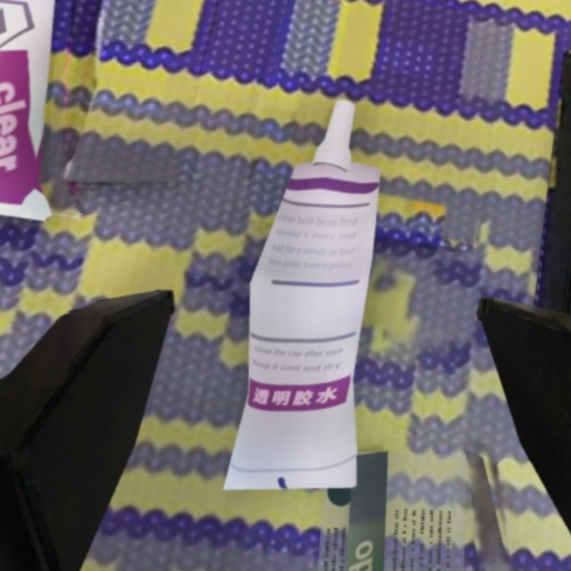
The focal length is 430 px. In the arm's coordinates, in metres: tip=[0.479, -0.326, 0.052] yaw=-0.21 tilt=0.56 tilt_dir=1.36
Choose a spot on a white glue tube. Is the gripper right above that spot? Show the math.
White glue tube: at (300, 355)
Where the gripper would land: (317, 301)
Error right in the picture ≈ -0.005 m
Error up in the picture ≈ -0.020 m
Picture right, in the arm's axes = (cos(yaw), sin(yaw)) = (cos(-0.21), sin(-0.21)) = (0.978, -0.208)
Picture up, in the arm's axes = (-sin(yaw), cos(yaw)) = (0.208, 0.978)
Move = error right * picture right + error up * picture up = -0.005 * (0.978, -0.208) + (-0.020) * (0.208, 0.978) = (-0.009, -0.019) m
New position = tip + move = (0.479, -0.326) + (-0.009, -0.019) = (0.470, -0.345) m
Length of the move = sqrt((-0.009)^2 + (-0.019)^2) = 0.021 m
Lined up (within 0.02 m)? 0.021 >= 0.02, so no
